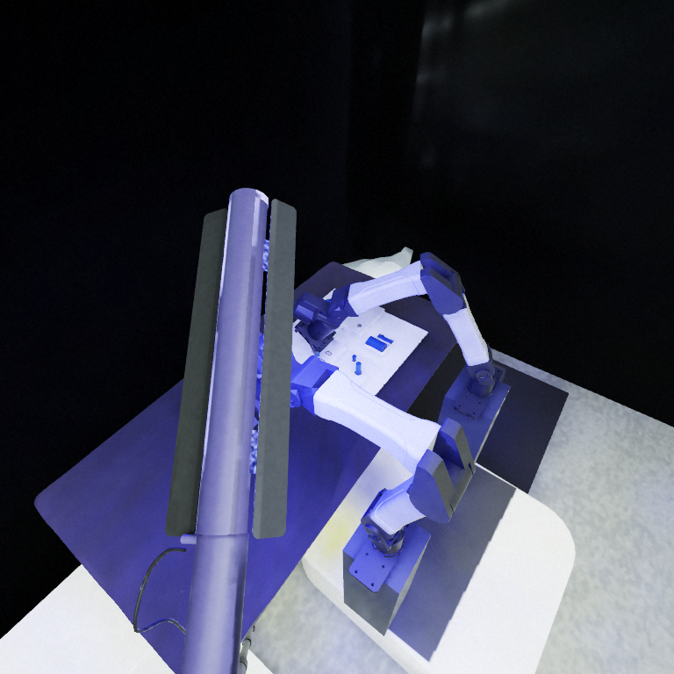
ok so the surface at (367,333) and the light stand at pixel (223,409), which one is further away from the camera in this shot surface at (367,333)
How far back from the lens is the surface at (433,553), in metres? Just the number. 1.311
Which is the far one, the surface at (211,311) or the surface at (256,593)? surface at (256,593)
